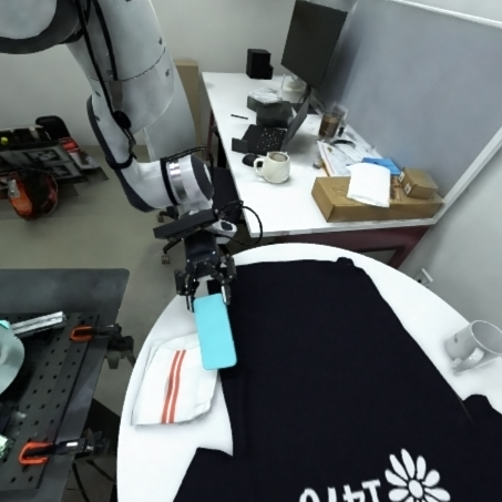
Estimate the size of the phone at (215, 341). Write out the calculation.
Physical size ≈ 14.2 cm
Edge pixels: (206, 296), (220, 367)
Apparent size = √((220 - 206)² + (367 - 296)²) = 72 px
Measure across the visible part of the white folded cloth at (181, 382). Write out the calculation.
Physical size ≈ 15.7 cm
Edge pixels: (143, 373), (213, 391)
Apparent size = √((213 - 143)² + (391 - 373)²) = 72 px
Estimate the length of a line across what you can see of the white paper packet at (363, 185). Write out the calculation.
Physical size ≈ 15.7 cm
Edge pixels: (349, 185), (390, 185)
Apparent size = 390 - 349 = 41 px
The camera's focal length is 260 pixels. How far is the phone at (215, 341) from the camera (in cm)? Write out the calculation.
Distance from the camera = focal length × physical size / apparent size = 260 × 14.2 / 72 = 51.3 cm
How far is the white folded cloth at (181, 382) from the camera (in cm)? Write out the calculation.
Distance from the camera = focal length × physical size / apparent size = 260 × 15.7 / 72 = 56.7 cm
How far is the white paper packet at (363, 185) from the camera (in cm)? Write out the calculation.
Distance from the camera = focal length × physical size / apparent size = 260 × 15.7 / 41 = 99.6 cm
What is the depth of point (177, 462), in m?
0.477
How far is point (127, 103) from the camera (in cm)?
33.6
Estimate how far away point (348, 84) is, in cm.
149.1
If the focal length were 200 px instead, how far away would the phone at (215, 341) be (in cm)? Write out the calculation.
Distance from the camera = focal length × physical size / apparent size = 200 × 14.2 / 72 = 39.4 cm
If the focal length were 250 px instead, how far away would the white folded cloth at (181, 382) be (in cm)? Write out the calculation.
Distance from the camera = focal length × physical size / apparent size = 250 × 15.7 / 72 = 54.5 cm
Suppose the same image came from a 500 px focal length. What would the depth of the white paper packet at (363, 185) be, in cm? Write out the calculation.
Distance from the camera = focal length × physical size / apparent size = 500 × 15.7 / 41 = 191.5 cm
